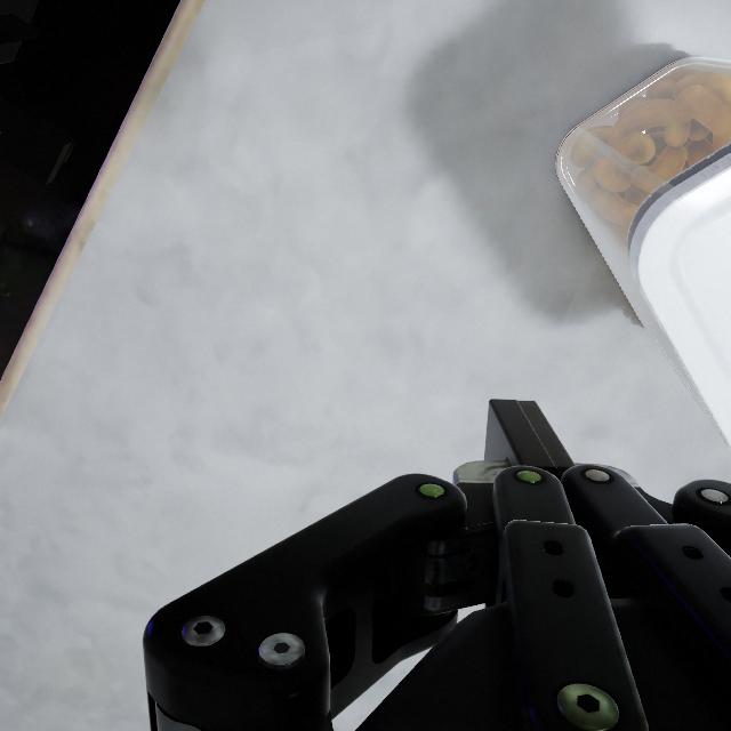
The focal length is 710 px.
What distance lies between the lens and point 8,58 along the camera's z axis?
0.943 metres

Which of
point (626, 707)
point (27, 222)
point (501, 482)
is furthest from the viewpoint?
point (27, 222)

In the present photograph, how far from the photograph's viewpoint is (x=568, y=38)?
14.08 inches

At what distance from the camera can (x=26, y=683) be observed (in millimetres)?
597

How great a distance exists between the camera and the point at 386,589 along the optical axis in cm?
12.9

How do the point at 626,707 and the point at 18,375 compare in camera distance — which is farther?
the point at 18,375

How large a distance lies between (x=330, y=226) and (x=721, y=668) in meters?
0.350

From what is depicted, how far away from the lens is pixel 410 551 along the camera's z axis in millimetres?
118

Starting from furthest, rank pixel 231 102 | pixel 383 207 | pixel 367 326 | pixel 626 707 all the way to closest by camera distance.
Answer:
pixel 367 326 > pixel 383 207 > pixel 231 102 > pixel 626 707

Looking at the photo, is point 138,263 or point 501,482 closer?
point 501,482

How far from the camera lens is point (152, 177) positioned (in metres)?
0.394

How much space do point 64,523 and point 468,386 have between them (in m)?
0.308

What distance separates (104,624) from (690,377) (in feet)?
1.592

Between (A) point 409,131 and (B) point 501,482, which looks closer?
(B) point 501,482

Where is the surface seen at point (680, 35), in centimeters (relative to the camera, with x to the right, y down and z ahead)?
(15.9, -16.6, 35.6)

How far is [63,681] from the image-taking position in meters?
0.595

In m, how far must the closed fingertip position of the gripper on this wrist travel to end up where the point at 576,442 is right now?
0.321

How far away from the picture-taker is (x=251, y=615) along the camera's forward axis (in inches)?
3.48

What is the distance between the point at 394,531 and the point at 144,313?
14.09 inches

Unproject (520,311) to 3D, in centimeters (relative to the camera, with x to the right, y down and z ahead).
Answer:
(9.4, -3.3, 42.9)

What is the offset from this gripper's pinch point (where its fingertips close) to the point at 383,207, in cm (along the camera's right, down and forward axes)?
(-2.6, -10.7, 22.8)

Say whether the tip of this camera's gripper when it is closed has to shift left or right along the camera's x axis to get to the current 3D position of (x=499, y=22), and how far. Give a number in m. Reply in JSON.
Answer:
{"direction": "right", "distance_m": 0.032}

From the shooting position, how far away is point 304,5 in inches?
13.86

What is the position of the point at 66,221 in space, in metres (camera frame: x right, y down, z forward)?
(-0.500, -0.242, 1.183)

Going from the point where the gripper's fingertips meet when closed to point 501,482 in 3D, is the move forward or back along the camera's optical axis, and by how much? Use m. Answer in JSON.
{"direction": "back", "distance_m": 0.049}

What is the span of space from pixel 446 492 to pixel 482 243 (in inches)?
12.16

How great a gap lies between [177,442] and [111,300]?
10.7 centimetres
